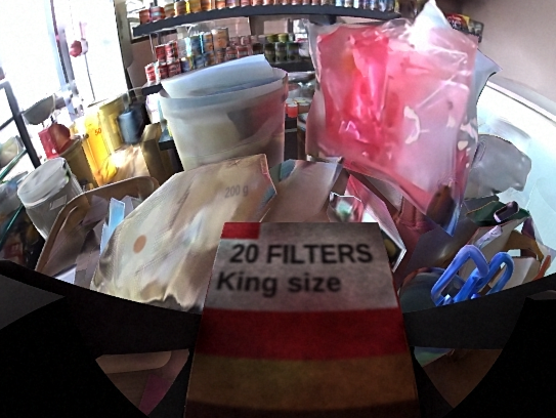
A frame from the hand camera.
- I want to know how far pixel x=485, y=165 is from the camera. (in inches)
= 8.6
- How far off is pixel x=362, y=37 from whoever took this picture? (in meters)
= 0.284
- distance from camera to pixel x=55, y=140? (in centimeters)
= 126.9
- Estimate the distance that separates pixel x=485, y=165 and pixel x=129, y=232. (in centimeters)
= 34.7
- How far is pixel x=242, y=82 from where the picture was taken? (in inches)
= 12.1
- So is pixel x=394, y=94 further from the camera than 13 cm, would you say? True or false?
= True.
